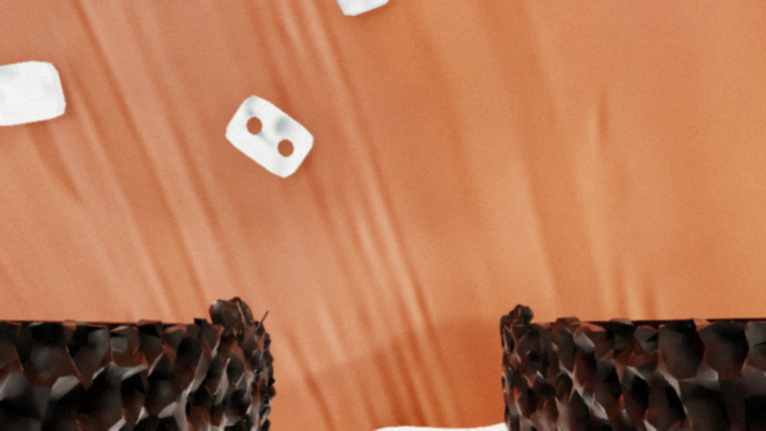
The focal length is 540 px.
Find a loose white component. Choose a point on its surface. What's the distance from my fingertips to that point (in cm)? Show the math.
Where the fingertips would meet: at (383, 366), depth ≈ 8.2 cm
Loose white component: at (247, 143), depth ≈ 12.1 cm
Forward = object depth - fingertip depth = 12.1 - 8.2 = 3.9 cm
Right of the fingertips ≈ -3.1 cm
Down from the fingertips ≈ -3.9 cm
Total distance = √(forward² + right² + down²) = √(3.9² + (-3.1)² + (-3.9)²) = 6.3 cm
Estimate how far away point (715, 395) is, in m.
0.033
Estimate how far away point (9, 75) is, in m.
0.118
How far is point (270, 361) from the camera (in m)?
0.080
